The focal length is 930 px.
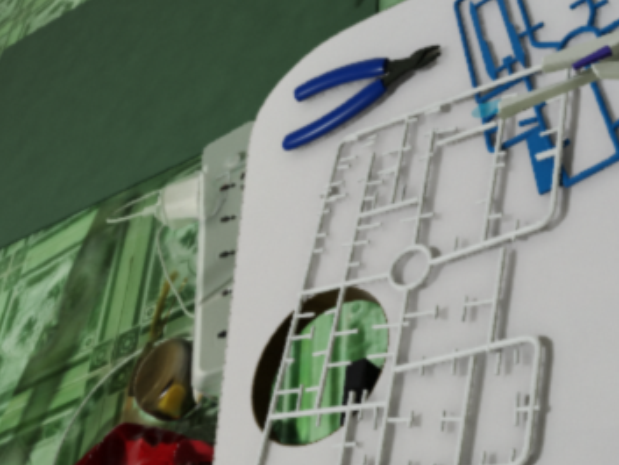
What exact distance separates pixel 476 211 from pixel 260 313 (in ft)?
0.462

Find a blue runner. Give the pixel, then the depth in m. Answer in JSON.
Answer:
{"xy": [502, 4], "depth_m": 0.526}

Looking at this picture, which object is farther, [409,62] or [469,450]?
[409,62]

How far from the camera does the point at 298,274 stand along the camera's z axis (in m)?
0.519

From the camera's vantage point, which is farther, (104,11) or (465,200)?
(104,11)

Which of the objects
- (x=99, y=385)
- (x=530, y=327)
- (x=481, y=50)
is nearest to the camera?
(x=530, y=327)

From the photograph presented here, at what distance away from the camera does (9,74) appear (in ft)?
6.703

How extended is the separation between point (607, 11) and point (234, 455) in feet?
0.971

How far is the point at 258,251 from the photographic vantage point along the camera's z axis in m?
0.556

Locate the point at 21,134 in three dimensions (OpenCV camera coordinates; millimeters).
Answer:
(-552, -189, 1780)

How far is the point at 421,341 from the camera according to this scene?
0.431m

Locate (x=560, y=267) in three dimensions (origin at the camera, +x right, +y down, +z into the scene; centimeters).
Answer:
(10.9, 1.5, 40.1)

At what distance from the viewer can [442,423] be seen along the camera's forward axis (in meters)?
0.391

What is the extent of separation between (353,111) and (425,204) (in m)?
0.103

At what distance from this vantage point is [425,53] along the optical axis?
0.544m

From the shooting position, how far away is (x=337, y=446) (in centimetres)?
42.4

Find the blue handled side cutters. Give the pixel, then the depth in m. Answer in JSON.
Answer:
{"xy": [372, 90], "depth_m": 0.554}

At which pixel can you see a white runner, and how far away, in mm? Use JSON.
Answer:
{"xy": [328, 351], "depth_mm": 462}

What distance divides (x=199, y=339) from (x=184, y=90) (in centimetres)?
55.0

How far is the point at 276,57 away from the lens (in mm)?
1278
